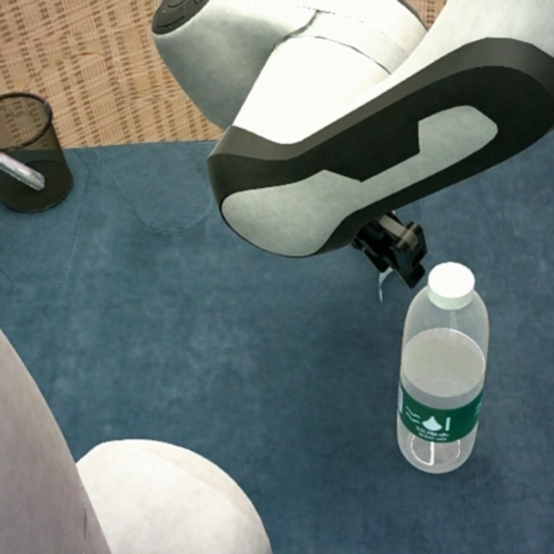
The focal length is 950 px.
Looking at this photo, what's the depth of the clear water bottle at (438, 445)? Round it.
about 75 centimeters
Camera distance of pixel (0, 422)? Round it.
about 16 centimeters
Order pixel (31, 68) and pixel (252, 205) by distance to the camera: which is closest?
pixel (252, 205)
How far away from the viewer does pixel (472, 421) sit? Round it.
about 73 centimeters
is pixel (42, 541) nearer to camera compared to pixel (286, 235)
yes
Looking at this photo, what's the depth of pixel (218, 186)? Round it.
about 56 centimeters
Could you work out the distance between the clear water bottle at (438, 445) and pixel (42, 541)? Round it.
about 60 centimeters
